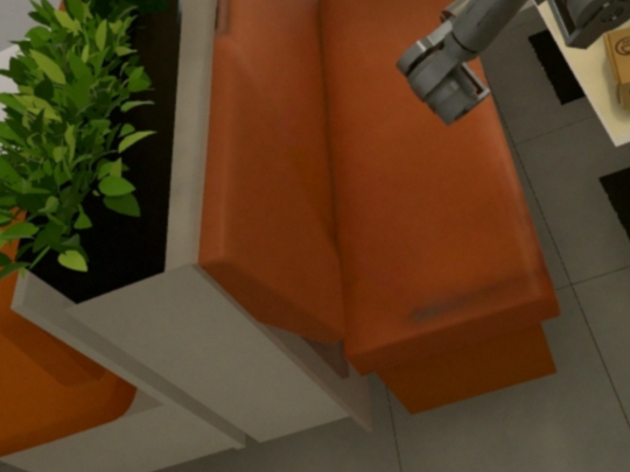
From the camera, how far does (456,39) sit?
915 mm

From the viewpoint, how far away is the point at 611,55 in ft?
3.992

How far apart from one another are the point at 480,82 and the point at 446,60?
0.072 metres

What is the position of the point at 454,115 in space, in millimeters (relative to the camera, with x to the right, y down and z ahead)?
(205, -174, 945)

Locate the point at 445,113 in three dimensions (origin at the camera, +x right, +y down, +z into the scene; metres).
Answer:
(0.193, -0.179, 0.953)

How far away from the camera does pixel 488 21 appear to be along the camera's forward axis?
837mm

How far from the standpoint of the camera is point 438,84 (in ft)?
3.102

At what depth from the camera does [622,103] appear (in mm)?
1170

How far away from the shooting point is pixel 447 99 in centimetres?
94.3

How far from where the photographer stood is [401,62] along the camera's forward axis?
0.965 meters

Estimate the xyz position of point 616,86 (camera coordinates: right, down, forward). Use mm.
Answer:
(557, -275, 1177)

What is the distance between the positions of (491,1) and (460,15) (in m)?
0.060

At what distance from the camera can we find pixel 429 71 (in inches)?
37.09

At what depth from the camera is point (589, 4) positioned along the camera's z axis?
26.10 inches
